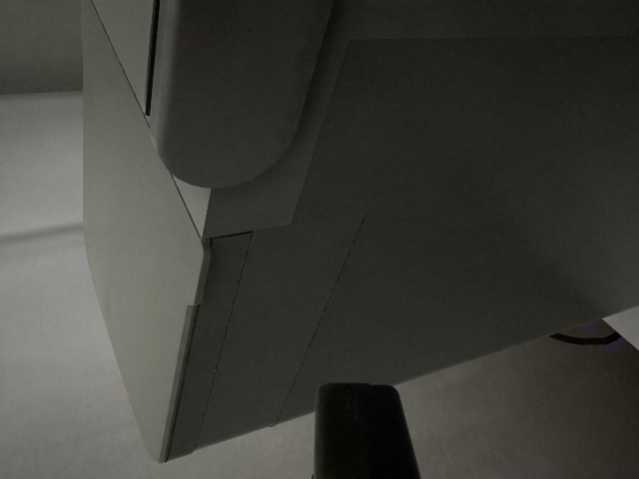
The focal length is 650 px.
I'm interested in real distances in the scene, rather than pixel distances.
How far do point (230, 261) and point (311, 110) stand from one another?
0.042 m

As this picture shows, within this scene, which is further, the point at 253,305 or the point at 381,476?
the point at 253,305

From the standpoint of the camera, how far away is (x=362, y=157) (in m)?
0.138

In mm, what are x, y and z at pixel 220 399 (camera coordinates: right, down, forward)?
(-30, 48, 193)

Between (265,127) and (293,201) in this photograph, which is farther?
(293,201)

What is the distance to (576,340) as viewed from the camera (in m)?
0.499

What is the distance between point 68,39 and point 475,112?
885 millimetres

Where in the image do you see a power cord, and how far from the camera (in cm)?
[586,342], 49.7 cm

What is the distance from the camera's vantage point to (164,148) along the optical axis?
0.108m

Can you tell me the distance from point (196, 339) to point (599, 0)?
119 millimetres

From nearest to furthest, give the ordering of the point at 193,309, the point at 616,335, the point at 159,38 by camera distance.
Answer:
1. the point at 159,38
2. the point at 193,309
3. the point at 616,335

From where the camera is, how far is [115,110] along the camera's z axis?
18.3 centimetres

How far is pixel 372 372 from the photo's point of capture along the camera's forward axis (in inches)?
9.09

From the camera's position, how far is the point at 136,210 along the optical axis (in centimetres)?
18.0

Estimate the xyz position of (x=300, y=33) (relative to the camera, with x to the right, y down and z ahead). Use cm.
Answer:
(-0.3, -3.3, 10.3)

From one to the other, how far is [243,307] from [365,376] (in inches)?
3.31

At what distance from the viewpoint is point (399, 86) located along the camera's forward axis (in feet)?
0.416

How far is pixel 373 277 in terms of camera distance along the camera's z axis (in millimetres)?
179
